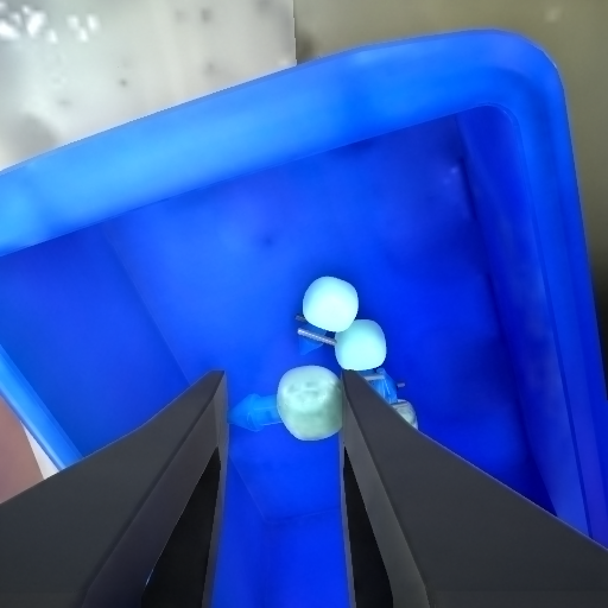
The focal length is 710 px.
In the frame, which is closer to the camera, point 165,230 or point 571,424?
point 571,424

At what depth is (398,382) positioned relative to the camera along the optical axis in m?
0.19

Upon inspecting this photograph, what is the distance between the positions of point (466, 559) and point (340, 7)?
114mm

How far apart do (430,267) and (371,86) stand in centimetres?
8.1

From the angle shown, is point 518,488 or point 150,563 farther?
point 518,488

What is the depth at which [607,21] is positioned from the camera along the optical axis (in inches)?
5.59

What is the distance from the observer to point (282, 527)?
8.59 inches

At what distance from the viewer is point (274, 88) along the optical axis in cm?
9.5

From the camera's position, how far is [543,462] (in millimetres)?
184

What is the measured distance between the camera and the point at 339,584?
0.649 feet

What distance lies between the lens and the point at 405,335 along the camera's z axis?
0.18m

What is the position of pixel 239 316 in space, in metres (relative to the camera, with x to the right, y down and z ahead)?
(-0.016, 0.003, 0.178)

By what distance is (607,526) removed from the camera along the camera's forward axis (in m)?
0.14

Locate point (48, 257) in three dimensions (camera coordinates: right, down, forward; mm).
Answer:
(-50, -9, 139)

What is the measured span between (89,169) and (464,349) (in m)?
0.11

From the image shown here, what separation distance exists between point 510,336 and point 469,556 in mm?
118

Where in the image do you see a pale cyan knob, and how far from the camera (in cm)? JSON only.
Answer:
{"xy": [337, 298], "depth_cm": 16.4}
